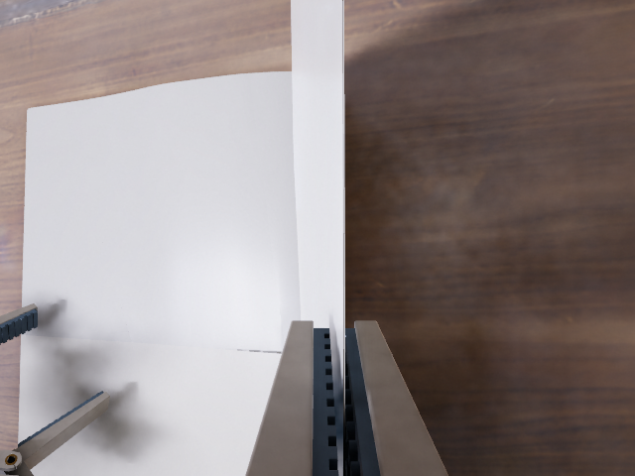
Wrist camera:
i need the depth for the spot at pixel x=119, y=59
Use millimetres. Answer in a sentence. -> Relative to the camera, the spot at pixel x=119, y=59 sits at a depth of 370 millimeters.
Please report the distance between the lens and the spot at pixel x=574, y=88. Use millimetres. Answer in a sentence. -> The spot at pixel x=574, y=88 is at a depth of 273 millimeters.
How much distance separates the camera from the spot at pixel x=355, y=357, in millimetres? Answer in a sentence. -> The spot at pixel x=355, y=357 appears at a camera distance of 83 millimeters.
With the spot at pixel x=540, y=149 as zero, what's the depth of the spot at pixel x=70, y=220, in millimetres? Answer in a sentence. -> Relative to the spot at pixel x=540, y=149, the spot at pixel x=70, y=220 is further back by 94 millimeters.
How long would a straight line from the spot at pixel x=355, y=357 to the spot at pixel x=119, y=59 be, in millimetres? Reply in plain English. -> Straight-line distance, the spot at pixel x=355, y=357 to the spot at pixel x=119, y=59: 358 millimeters.
